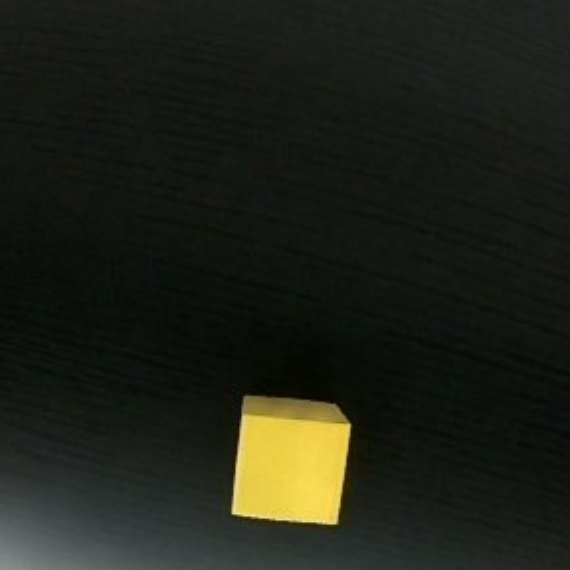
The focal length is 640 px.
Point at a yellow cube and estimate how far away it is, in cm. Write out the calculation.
Pixel: (272, 430)
Endpoints: (237, 454), (346, 465)
Size in pixels = √((346 - 237)² + (465 - 454)²) = 110 px
Physical size ≈ 3.4 cm
Distance = focal length × physical size / size in pixels = 640 × 3.4 / 110 = 19.8 cm
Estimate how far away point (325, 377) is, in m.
0.23
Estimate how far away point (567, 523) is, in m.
0.24
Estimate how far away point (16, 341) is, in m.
0.23
